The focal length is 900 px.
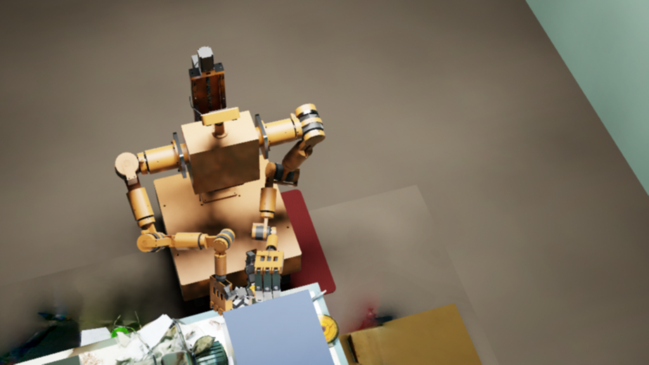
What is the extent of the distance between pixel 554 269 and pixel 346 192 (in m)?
1.155

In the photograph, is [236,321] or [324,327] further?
[324,327]

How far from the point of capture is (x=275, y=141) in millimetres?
3855

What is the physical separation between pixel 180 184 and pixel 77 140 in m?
0.873

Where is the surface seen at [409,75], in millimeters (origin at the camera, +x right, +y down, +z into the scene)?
(504, -640, 5355)

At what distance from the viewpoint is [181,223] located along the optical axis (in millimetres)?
4305

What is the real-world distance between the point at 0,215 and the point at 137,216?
4.188 feet

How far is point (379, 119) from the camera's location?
5148mm

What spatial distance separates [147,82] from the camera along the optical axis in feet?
17.175

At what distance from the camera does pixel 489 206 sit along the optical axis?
15.855ft

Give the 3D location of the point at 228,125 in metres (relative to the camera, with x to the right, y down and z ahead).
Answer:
(-0.405, -0.242, 3.790)

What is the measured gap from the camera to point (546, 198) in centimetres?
487.8

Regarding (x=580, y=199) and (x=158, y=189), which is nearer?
(x=158, y=189)

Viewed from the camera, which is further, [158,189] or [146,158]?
[158,189]

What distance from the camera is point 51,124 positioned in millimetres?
5024

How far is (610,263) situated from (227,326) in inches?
87.19

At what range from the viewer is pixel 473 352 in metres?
4.271
